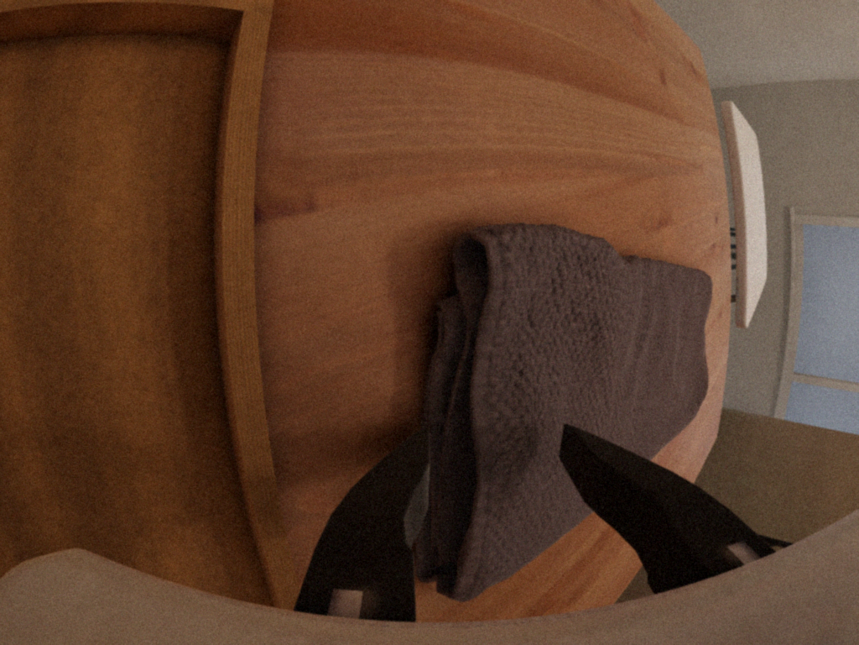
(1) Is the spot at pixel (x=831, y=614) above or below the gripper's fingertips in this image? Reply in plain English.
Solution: In the image, the spot at pixel (x=831, y=614) is below the gripper's fingertips.
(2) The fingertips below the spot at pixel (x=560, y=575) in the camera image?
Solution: No.
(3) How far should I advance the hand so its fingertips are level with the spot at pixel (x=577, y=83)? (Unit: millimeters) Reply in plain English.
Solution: It's 93 mm.
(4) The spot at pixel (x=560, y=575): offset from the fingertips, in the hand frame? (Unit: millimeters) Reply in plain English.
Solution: 82 mm to the right, 176 mm down and 101 mm forward to reach the spot at pixel (x=560, y=575).
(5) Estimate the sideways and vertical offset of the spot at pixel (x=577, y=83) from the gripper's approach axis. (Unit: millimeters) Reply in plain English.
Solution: Aligning the claw with the spot at pixel (x=577, y=83) in gripper coordinates takes 68 mm to the right and 186 mm up.
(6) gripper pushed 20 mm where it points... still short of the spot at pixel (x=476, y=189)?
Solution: yes
